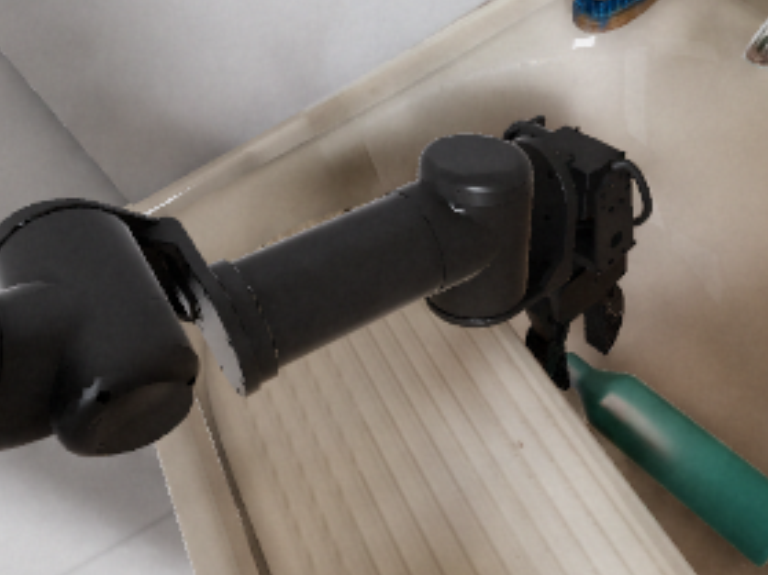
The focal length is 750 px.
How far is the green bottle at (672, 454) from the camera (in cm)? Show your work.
Real size ≈ 6.1 cm
Endpoints: (653, 478), (697, 423)
Size in pixels = sqrt((697 - 653)^2 + (478 - 423)^2) = 70 px
Depth = focal length * real size / size in pixels = 750 * 6.1 / 70 = 65.4 cm
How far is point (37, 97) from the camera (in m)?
0.581
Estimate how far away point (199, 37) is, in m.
0.596
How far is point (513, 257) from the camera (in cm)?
50.3
